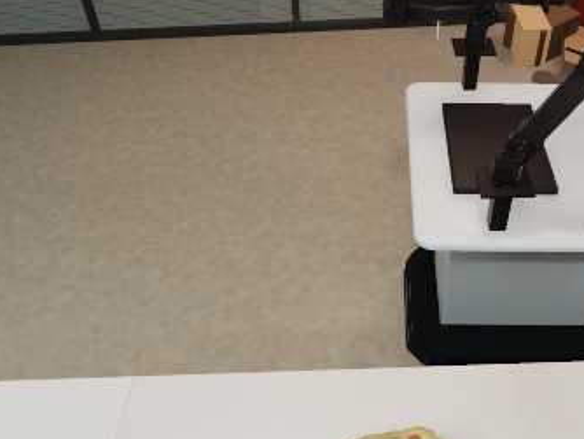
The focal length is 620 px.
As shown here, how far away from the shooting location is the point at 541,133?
115.3 cm

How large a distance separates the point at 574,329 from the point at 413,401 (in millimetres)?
1019

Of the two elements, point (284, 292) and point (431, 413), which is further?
point (284, 292)

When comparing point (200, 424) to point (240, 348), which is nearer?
point (200, 424)

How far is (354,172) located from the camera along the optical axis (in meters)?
2.703

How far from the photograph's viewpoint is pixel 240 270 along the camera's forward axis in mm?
2363

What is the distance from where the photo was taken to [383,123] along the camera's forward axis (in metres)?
2.944

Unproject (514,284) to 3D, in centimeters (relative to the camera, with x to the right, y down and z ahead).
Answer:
(66.1, 19.2, 177.0)

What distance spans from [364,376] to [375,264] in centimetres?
117.9

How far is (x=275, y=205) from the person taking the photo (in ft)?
8.519

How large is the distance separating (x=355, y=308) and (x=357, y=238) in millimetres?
336

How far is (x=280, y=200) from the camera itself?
261.7 centimetres

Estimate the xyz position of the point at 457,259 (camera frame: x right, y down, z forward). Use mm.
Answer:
(472, 114, 1720)

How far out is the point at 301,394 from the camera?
3.760 feet

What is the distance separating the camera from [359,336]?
209.8 cm

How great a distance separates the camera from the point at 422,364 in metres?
1.995

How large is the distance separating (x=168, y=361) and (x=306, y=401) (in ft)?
3.520

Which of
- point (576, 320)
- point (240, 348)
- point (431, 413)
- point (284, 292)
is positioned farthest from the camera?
point (284, 292)

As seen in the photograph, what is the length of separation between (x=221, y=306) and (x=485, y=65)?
2000mm

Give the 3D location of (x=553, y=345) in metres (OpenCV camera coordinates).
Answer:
(0.809, 0.390, 1.844)

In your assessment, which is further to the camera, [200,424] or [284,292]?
[284,292]

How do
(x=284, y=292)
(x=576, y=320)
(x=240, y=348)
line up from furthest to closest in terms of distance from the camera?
(x=284, y=292) → (x=240, y=348) → (x=576, y=320)

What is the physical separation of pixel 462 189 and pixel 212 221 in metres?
1.313
